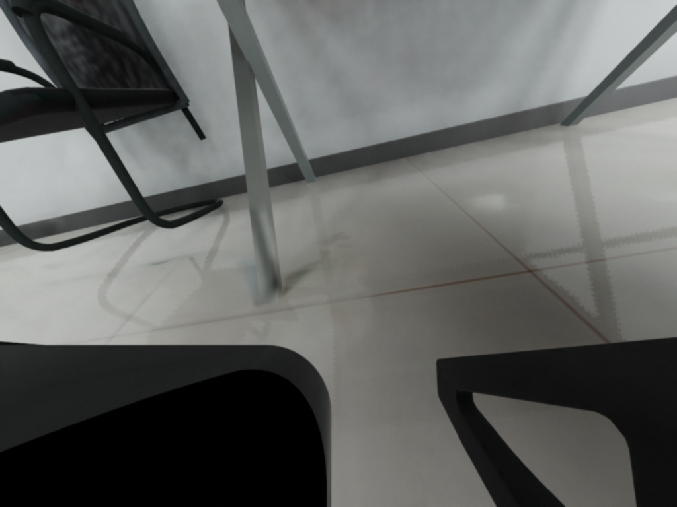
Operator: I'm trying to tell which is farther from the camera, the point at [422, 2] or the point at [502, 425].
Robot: The point at [422, 2]
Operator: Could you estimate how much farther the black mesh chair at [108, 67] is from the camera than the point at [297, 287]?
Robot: About 261 mm
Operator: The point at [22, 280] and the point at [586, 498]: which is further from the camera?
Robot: The point at [22, 280]
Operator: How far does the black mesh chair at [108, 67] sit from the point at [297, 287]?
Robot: About 985 mm
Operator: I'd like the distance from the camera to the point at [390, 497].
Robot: About 204 mm
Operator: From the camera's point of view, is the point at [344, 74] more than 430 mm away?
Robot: Yes
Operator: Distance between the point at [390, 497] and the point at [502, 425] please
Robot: About 132 mm
